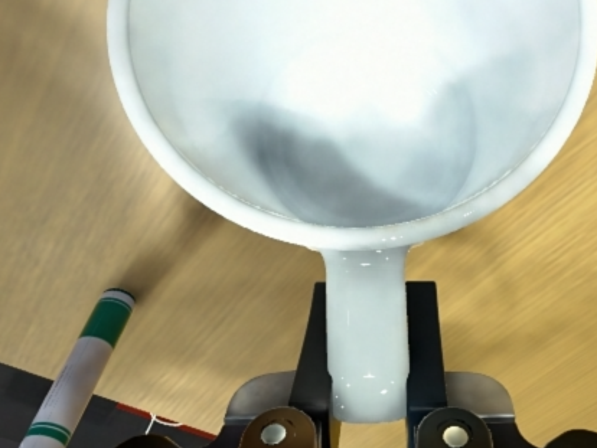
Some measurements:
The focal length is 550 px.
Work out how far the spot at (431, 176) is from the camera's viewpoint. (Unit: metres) 0.179
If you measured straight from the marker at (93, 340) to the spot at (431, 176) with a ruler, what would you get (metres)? 0.198
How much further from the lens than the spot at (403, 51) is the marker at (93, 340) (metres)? 0.112
